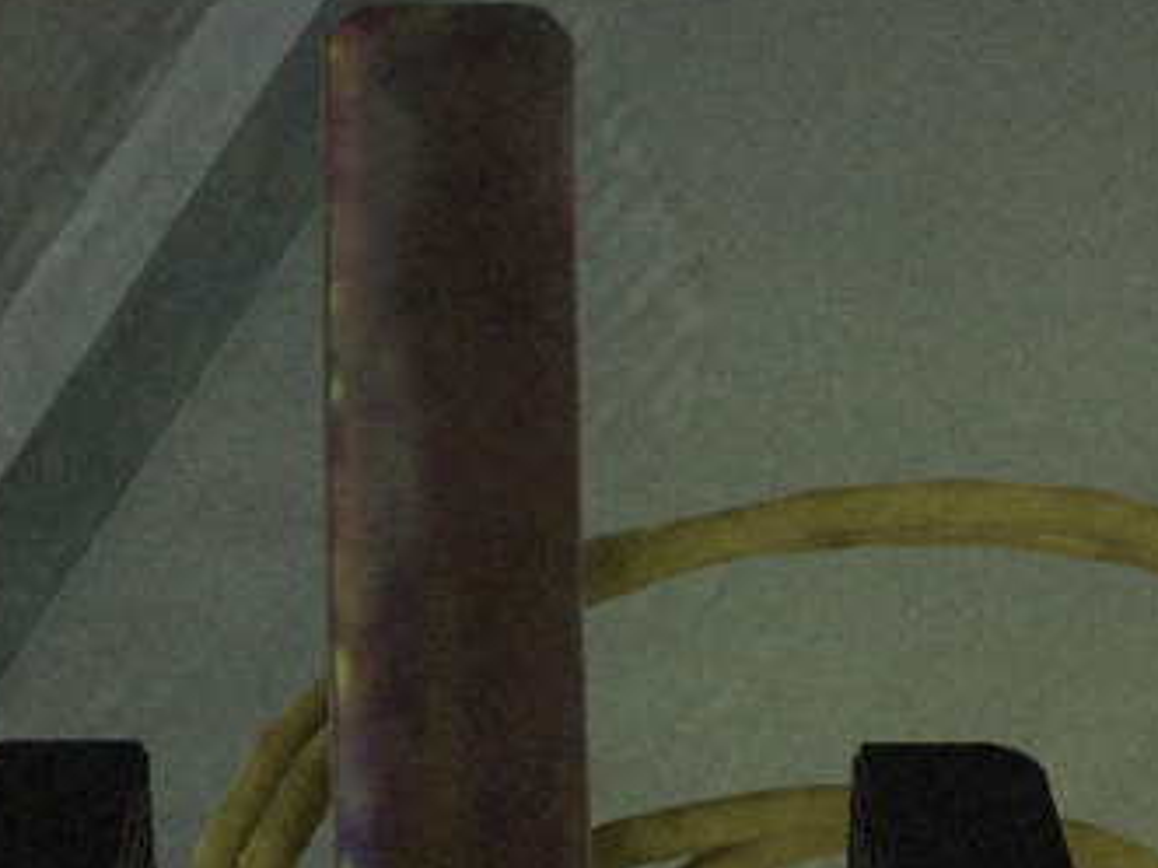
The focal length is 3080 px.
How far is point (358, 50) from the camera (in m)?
0.15
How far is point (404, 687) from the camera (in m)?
0.15
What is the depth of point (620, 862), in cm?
16.2
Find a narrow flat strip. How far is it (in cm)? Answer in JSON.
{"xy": [414, 414], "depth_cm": 15.4}
